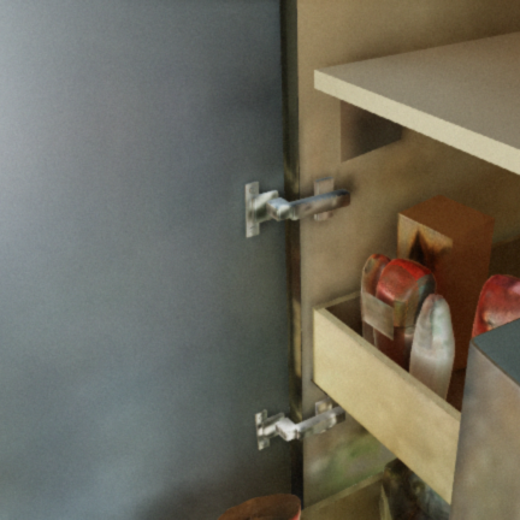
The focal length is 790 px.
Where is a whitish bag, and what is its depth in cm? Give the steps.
Pixel: (437, 348)
Endpoints: (412, 342), (454, 350)
Apparent span = √((454 - 412)² + (350 - 342)²) = 43 px
Actual span ≈ 4.4 cm
Distance from the camera = focal length · actual span / apparent span = 790 · 4.4 / 43 = 80.8 cm
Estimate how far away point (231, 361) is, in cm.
92.6
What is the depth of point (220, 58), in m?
0.764
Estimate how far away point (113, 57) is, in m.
0.710
